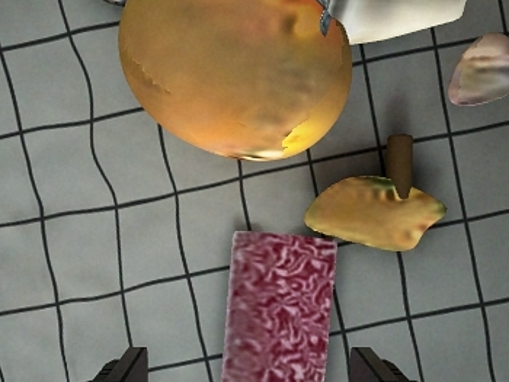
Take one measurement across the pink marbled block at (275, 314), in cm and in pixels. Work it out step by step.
Actual span: about 5.5 cm
Opposite edges: (227, 310), (329, 320)
Span in the image = sqrt((329 - 227)^2 + (320 - 310)^2) = 102 px
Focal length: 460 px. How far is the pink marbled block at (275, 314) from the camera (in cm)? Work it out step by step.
Distance from the camera = focal length * actual span / span in the image = 460 * 5.5 / 102 = 24.8 cm
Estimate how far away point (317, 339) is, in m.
0.246
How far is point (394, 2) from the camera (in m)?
0.178
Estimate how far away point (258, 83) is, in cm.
17.2
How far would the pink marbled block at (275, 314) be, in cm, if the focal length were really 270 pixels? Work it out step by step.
Distance from the camera = focal length * actual span / span in the image = 270 * 5.5 / 102 = 14.6 cm
